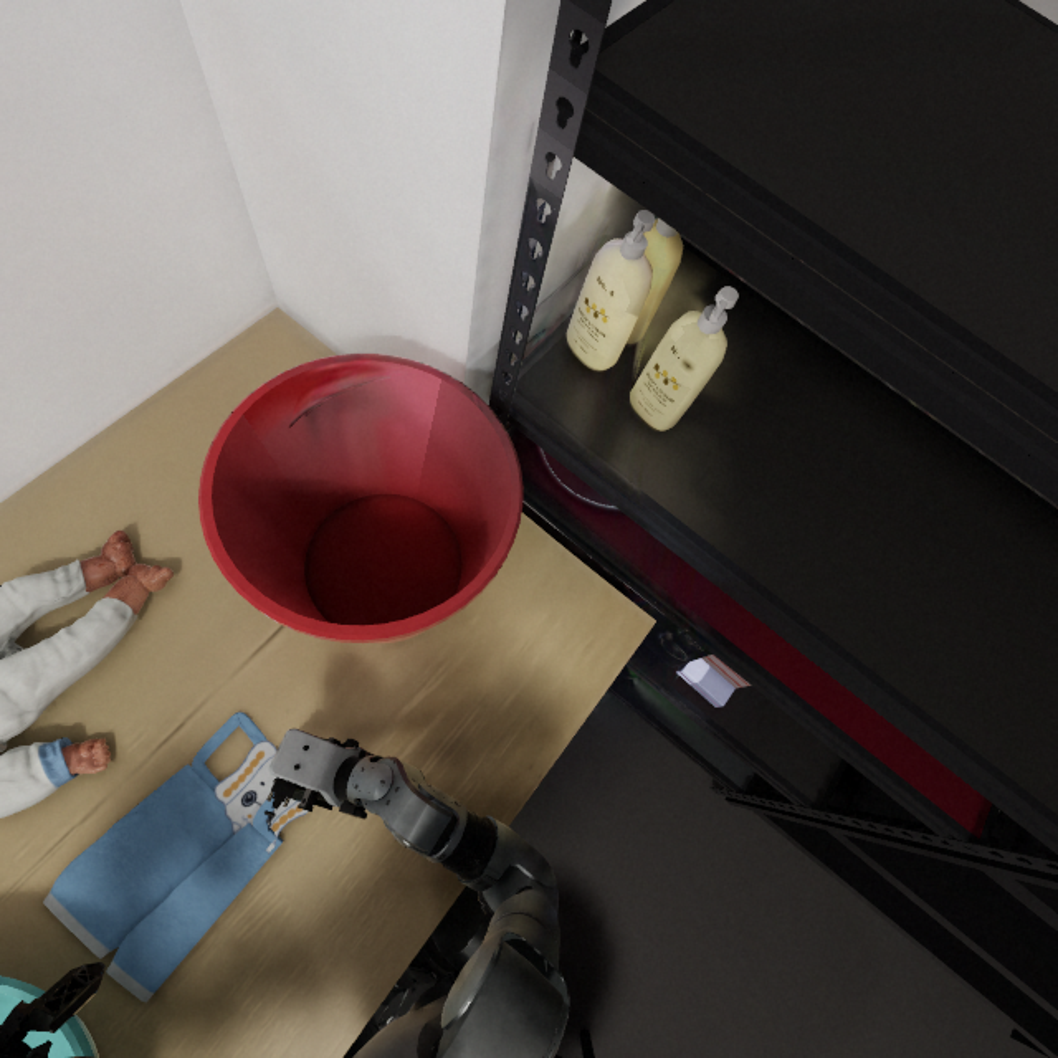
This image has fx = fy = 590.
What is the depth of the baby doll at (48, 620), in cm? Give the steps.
Physical size ≈ 14.8 cm
Edges: (12, 580), (92, 667)
Size in pixels = √((92 - 12)² + (667 - 580)²) = 118 px
Depth = focal length × physical size / size in pixels = 590 × 14.8 / 118 = 74.0 cm
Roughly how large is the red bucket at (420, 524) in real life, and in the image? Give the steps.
Physical size ≈ 31.5 cm
Edges: (198, 498), (521, 498)
Size in pixels = 521 - 198 = 323 px
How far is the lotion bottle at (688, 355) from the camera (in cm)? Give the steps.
Physical size ≈ 6.5 cm
Edges: (663, 338), (713, 372)
Size in pixels = √((713 - 663)² + (372 - 338)²) = 60 px
Depth = focal length × physical size / size in pixels = 590 × 6.5 / 60 = 63.9 cm
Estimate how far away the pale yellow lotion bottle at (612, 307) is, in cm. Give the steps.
Physical size ≈ 7.2 cm
Edges: (580, 293), (637, 318)
Size in pixels = √((637 - 580)² + (318 - 293)²) = 62 px
Depth = focal length × physical size / size in pixels = 590 × 7.2 / 62 = 68.5 cm
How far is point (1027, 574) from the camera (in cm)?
75.4
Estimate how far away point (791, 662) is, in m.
0.857
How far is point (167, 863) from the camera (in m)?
0.689
